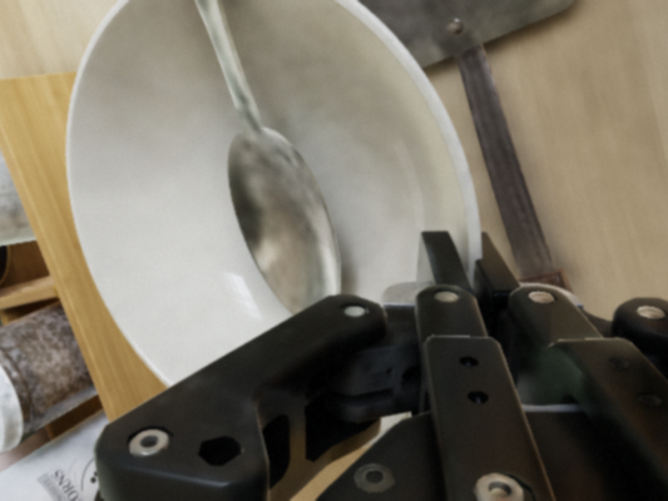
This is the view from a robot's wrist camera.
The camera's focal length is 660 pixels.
- is the spoon located at (276, 180) closer than 110 millimeters to the camera
Yes or no?
= No
- Farther one, the surface at (275, 431) or the surface at (4, 56)?
= surface at (4, 56)
- Let me know the depth of the surface at (245, 472). In millimeters, please.
= 81
